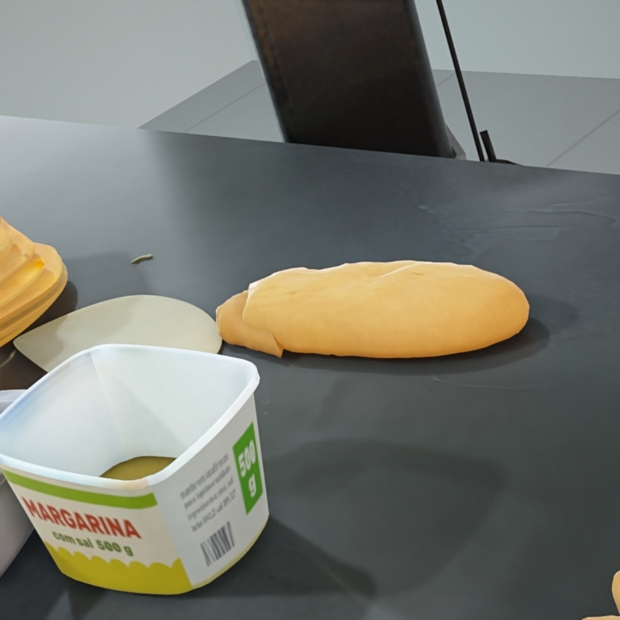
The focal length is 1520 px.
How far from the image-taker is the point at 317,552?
672 mm

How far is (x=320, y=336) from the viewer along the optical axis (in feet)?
2.657

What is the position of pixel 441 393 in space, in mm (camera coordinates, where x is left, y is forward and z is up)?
(-66, 760, -42)

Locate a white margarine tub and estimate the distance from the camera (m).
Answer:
(99, 496), 0.634 m

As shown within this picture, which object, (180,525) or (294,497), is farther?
(294,497)

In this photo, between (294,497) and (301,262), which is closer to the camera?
(294,497)

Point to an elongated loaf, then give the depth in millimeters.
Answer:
[424, 326], 778 millimeters

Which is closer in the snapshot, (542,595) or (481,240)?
(542,595)

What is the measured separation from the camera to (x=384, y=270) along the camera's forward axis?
0.820 m

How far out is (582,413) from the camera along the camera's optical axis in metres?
0.711

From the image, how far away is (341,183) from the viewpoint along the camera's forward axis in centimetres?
102.9

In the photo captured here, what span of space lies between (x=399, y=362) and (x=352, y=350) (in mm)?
26

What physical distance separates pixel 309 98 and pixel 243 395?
54.1 centimetres

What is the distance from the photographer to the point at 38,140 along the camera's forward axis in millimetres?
1290

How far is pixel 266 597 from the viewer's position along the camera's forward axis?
65.4cm

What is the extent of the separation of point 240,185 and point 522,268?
0.288 meters

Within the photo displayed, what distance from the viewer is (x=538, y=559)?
2.055ft

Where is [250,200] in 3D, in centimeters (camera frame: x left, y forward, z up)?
(4.1, 104.8, 7.6)

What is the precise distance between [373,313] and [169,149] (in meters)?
0.433
